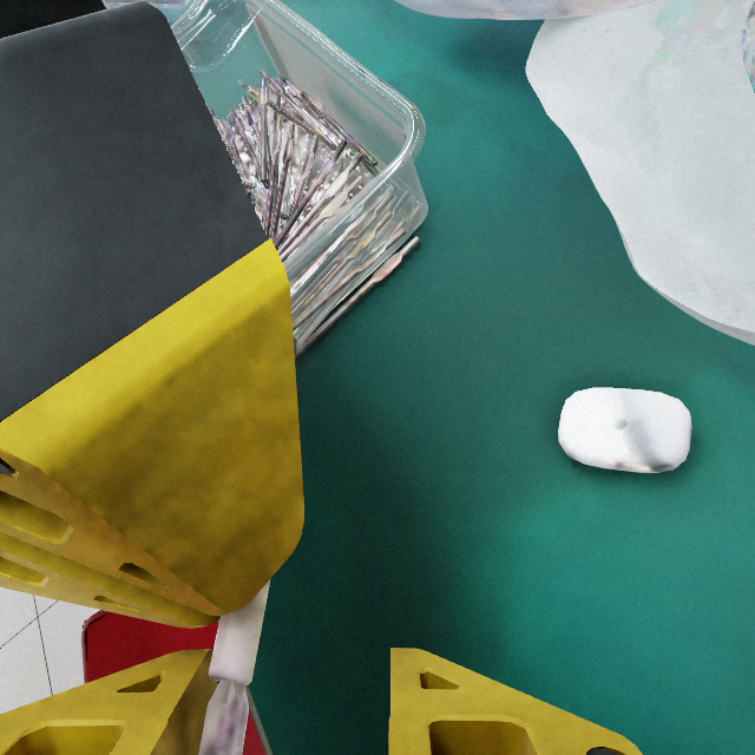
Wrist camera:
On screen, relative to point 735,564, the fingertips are lower.
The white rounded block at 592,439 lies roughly 12 cm from the fingertips.
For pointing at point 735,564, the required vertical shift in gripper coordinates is down.
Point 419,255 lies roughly 18 cm from the fingertips.
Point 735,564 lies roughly 12 cm from the fingertips.
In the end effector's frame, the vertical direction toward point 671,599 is down.
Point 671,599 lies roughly 11 cm from the fingertips.
